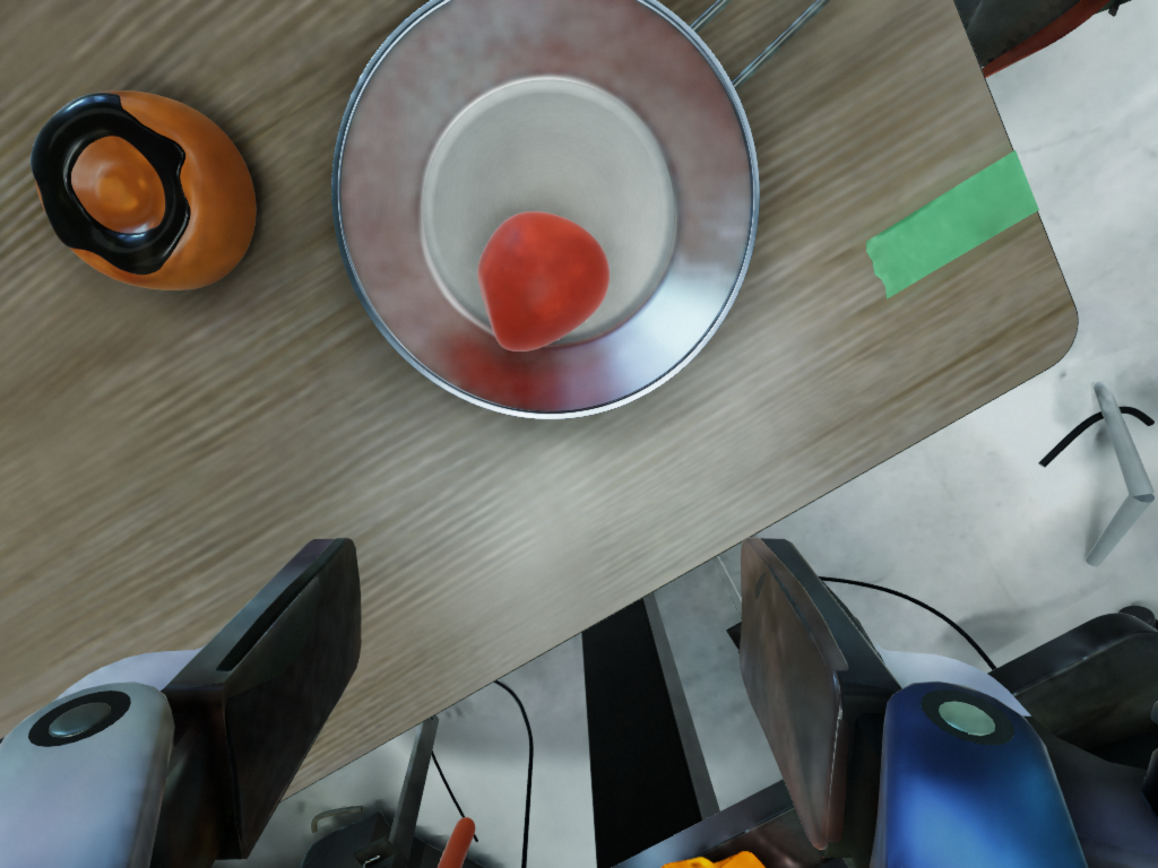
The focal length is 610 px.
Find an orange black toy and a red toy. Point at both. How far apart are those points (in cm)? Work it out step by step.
Orange black toy: pixel (153, 222), depth ≈ 19.3 cm
Red toy: pixel (537, 266), depth ≈ 18.3 cm
Offset in the image plane ≈ 12.3 cm
Depth offset = 19.3 − 18.3 = 1.0 cm
Straight-line distance = √(offset in the image plane² + depth offset²) = √(12.3² + 1.0²) = 12.3 cm
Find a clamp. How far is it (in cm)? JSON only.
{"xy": [396, 848], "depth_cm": 37.2}
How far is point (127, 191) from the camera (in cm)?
19.3
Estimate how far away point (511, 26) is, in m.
0.191
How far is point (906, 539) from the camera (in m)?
1.031
